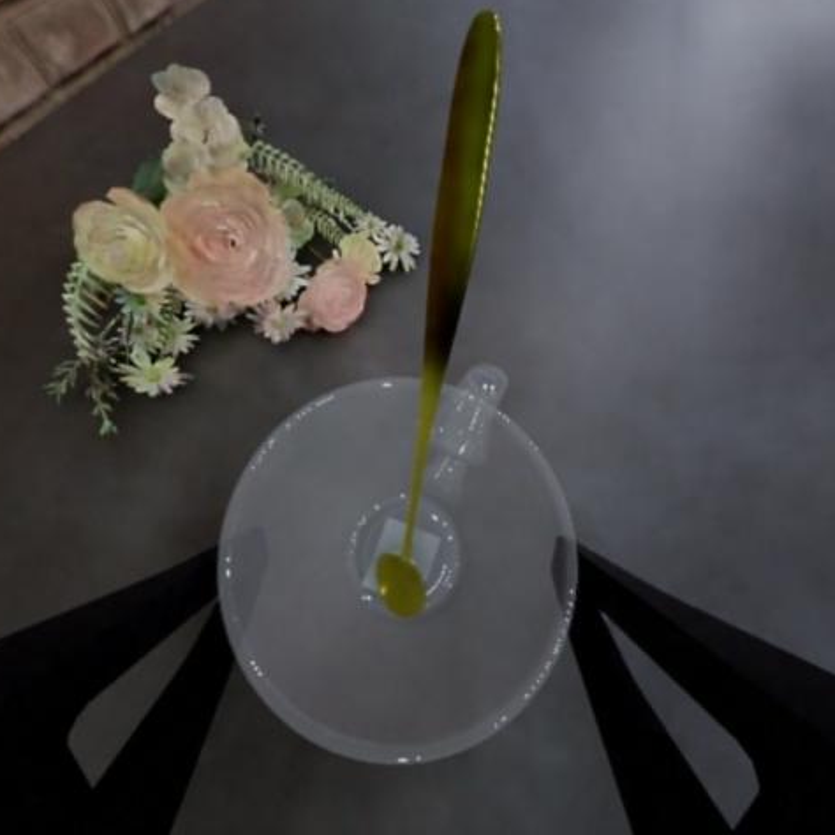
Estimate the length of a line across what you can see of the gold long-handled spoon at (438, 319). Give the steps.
Real size ~ 18.1 cm
Opposite edges: (396, 614), (483, 10)
Size in the image = sqrt((483 - 396)**2 + (614 - 10)**2) = 610 px
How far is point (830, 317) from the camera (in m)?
0.21
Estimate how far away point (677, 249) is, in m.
0.24
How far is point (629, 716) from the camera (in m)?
0.08
